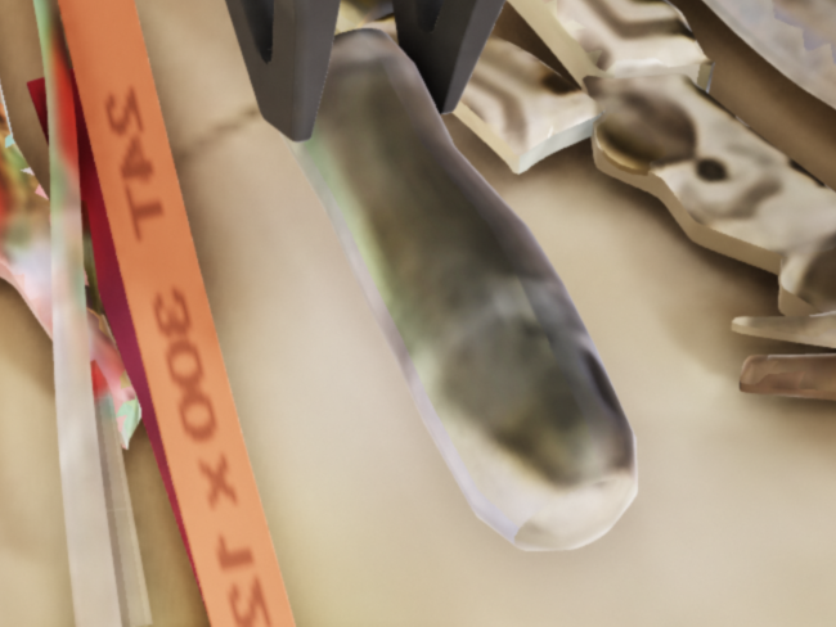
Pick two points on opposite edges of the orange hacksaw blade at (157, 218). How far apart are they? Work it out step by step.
Physical size ≈ 1.5 cm
Edges: (110, 230), (185, 211)
Apparent size = √((185 - 110)² + (230 - 211)²) = 77 px
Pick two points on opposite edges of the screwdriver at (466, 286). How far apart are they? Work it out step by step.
Physical size ≈ 3.3 cm
Edges: (379, 330), (542, 249)
Apparent size = √((542 - 379)² + (330 - 249)²) = 182 px
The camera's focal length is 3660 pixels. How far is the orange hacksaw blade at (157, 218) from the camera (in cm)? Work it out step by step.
Distance = focal length · physical size / apparent size = 3660 · 1.5 / 77 = 71.3 cm
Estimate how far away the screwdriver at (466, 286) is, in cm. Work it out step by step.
Distance = focal length · physical size / apparent size = 3660 · 3.3 / 182 = 66.4 cm
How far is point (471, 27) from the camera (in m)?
0.673
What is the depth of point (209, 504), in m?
0.680
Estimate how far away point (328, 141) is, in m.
0.675
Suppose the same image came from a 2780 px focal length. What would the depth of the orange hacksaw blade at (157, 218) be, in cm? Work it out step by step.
Distance = focal length · physical size / apparent size = 2780 · 1.5 / 77 = 54.2 cm
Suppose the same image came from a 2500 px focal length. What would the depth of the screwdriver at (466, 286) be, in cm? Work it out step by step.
Distance = focal length · physical size / apparent size = 2500 · 3.3 / 182 = 45.3 cm
